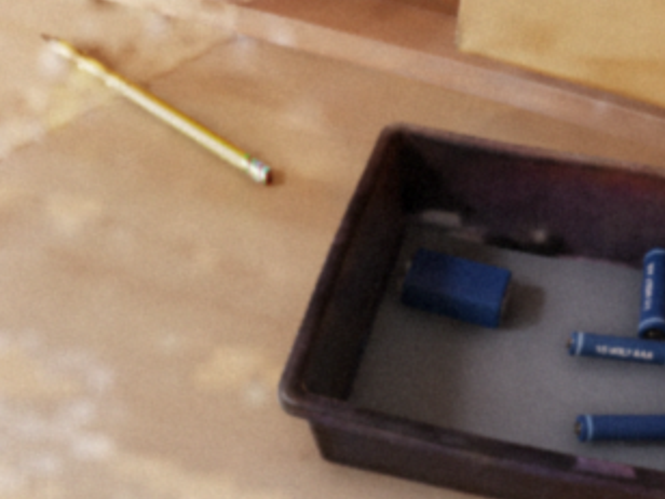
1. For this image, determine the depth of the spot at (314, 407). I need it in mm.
402 mm
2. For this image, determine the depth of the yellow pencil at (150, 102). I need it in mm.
599 mm
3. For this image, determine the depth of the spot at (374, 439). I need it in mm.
416 mm
